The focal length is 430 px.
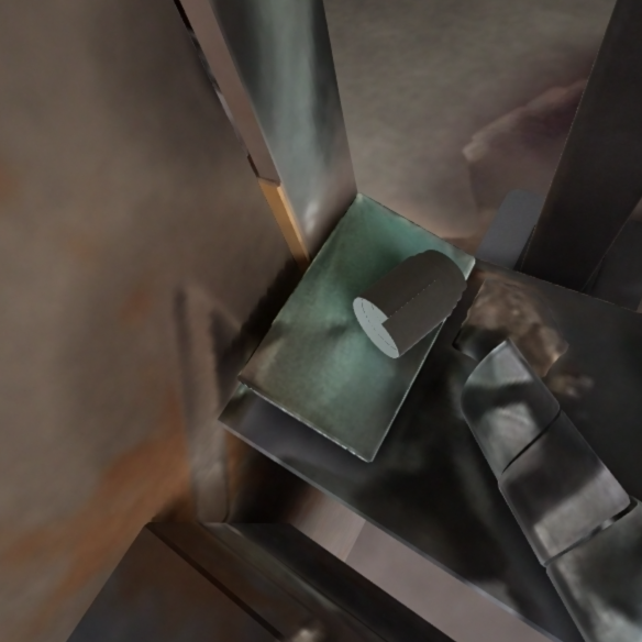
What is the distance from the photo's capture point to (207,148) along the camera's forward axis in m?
0.157

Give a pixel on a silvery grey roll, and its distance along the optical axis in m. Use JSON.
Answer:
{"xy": [560, 479], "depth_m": 0.156}

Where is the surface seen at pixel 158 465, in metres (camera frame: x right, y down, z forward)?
(-0.078, 0.070, 0.207)

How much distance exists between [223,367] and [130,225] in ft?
0.322

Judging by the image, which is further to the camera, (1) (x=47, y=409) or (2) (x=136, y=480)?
(2) (x=136, y=480)

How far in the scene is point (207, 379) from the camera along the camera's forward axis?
21.4 centimetres

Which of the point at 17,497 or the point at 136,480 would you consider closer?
the point at 17,497

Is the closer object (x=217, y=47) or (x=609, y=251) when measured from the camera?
(x=217, y=47)

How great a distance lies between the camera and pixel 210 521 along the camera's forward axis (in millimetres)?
280

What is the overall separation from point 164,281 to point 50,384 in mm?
51

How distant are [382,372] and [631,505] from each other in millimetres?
109

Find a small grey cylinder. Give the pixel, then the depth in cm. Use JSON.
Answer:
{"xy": [398, 305], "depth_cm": 18.1}

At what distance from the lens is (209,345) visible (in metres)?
0.204

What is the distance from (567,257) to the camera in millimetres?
1019

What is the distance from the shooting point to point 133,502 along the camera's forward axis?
0.662 ft

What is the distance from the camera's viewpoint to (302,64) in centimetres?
16.1

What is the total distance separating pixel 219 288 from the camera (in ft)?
0.635

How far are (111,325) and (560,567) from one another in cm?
18.0

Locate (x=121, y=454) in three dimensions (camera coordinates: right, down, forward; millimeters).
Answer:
(-84, 57, 182)
